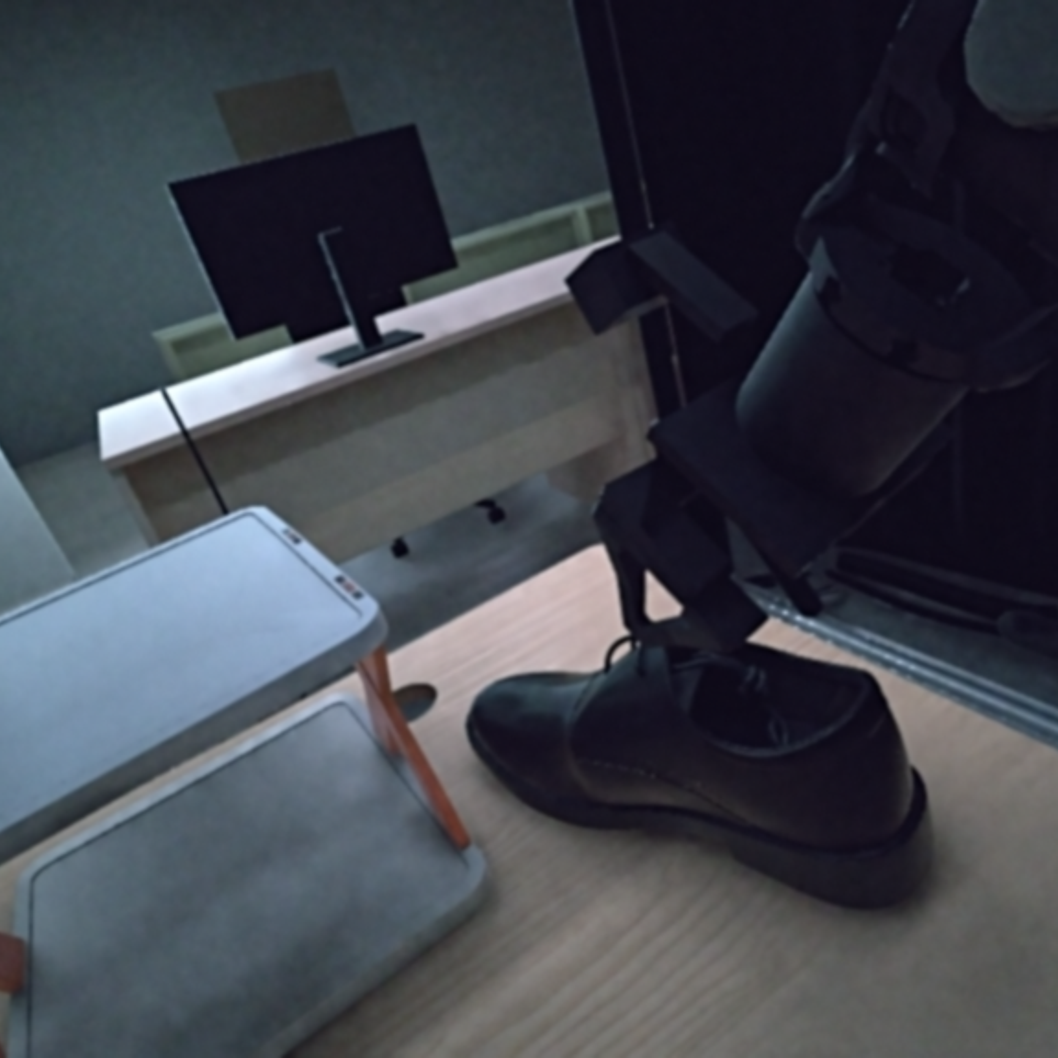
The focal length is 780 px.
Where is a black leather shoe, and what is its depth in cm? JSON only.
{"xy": [774, 720], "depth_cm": 39.0}
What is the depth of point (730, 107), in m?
1.600
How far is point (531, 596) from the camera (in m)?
0.704
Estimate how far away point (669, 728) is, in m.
0.373
